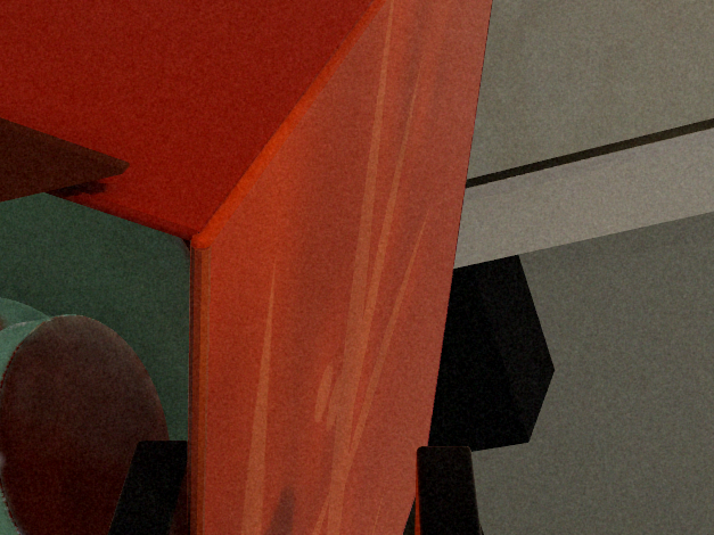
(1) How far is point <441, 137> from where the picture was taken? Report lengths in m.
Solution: 0.286 m
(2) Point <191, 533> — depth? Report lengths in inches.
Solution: 5.9 in
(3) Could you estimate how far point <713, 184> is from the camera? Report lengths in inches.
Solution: 72.4 in
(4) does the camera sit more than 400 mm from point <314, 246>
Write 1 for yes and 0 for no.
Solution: 0
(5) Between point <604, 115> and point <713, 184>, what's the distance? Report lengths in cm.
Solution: 18.3 cm
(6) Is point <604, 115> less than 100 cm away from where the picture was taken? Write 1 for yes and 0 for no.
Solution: 0
